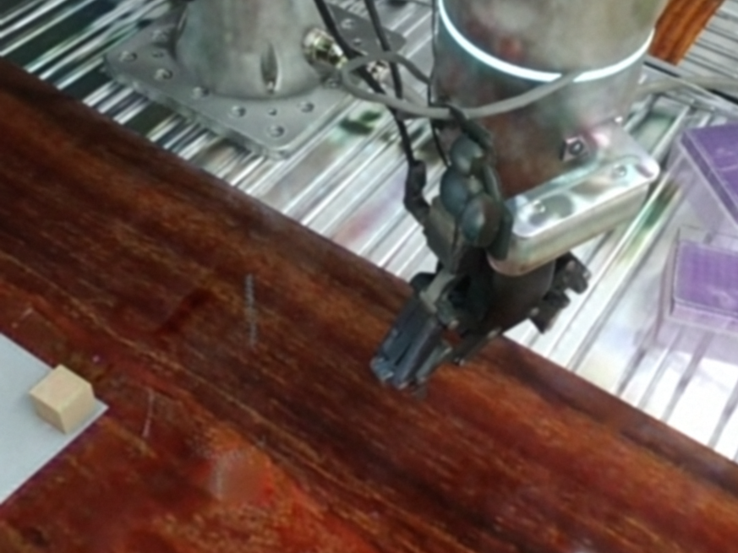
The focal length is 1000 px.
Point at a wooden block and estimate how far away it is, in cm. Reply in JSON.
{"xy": [64, 413], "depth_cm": 69.4}
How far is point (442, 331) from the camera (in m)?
0.61
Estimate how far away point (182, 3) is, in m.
1.05
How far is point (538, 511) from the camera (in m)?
0.71
